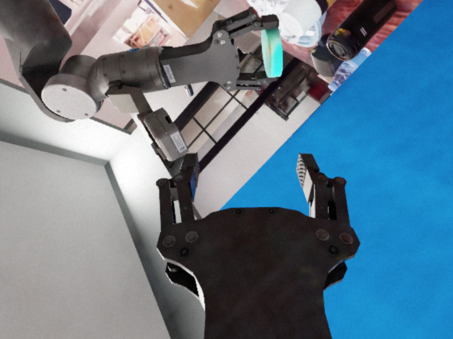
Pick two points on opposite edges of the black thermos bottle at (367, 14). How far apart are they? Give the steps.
True span ~ 8.0 cm
Endpoints: (357, 5), (381, 28)
Apparent span = sqrt((381 - 357)**2 + (28 - 5)**2) = 33 px
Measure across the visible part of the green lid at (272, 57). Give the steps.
True span ~ 5.6 cm
Endpoints: (269, 29), (275, 76)
Apparent span = sqrt((275 - 269)**2 + (76 - 29)**2) = 47 px
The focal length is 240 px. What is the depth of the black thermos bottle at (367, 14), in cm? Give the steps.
Distance = focal length * true span / apparent span = 240 * 8.0 / 33 = 58.2 cm
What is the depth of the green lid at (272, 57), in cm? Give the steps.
Distance = focal length * true span / apparent span = 240 * 5.6 / 47 = 28.6 cm
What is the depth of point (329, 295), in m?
0.332
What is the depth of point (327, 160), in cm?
39.9
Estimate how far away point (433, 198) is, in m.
0.310
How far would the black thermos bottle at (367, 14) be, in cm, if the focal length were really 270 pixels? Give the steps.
Distance = focal length * true span / apparent span = 270 * 8.0 / 33 = 65.5 cm
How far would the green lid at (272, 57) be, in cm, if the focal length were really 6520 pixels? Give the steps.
Distance = focal length * true span / apparent span = 6520 * 5.6 / 47 = 776.9 cm
